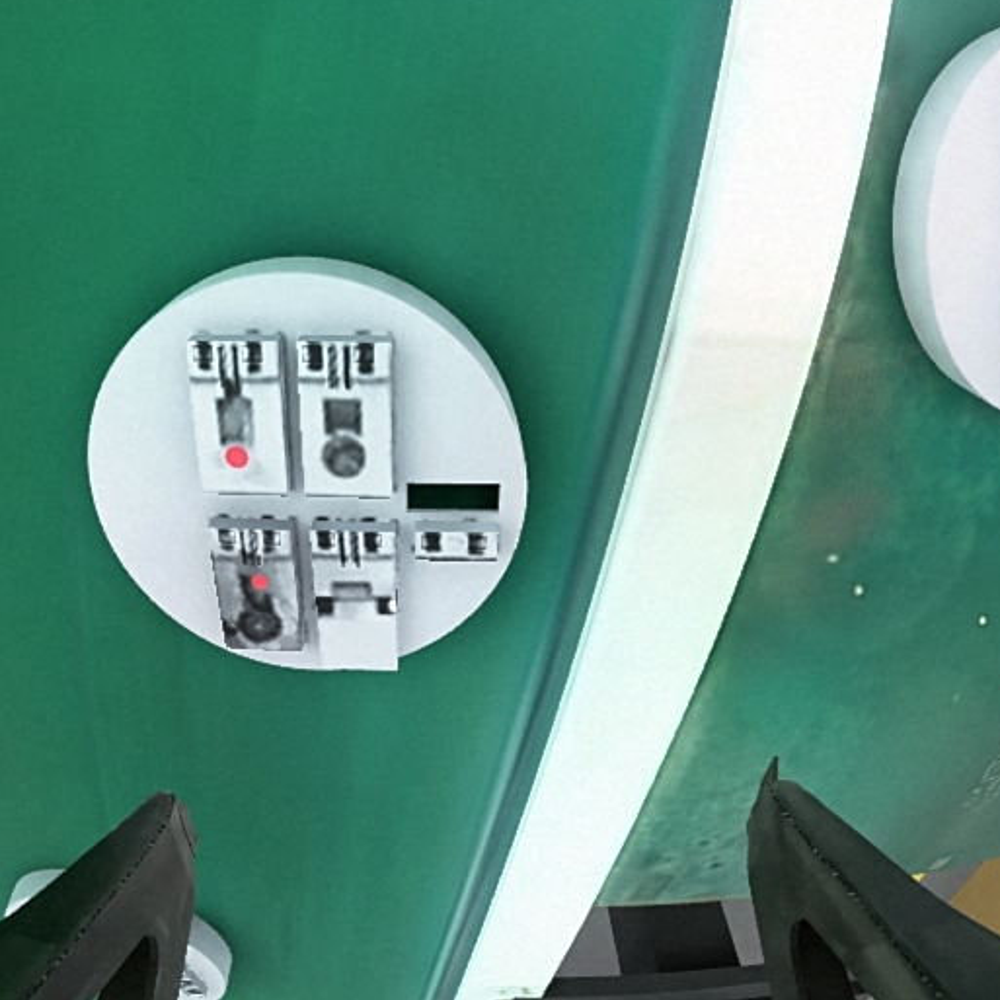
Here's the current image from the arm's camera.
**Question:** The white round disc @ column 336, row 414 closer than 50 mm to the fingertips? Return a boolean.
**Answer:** False

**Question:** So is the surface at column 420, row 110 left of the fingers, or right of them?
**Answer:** Left

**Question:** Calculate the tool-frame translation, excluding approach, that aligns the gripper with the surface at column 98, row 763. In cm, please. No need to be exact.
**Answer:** Left by 13 cm / down by 11 cm

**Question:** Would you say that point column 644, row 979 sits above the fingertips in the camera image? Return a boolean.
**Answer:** False

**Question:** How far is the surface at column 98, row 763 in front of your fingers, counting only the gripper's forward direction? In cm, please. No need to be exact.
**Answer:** About 10 cm

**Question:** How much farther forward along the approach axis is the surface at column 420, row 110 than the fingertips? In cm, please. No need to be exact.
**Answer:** About 11 cm

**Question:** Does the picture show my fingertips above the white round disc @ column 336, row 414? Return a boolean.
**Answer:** False

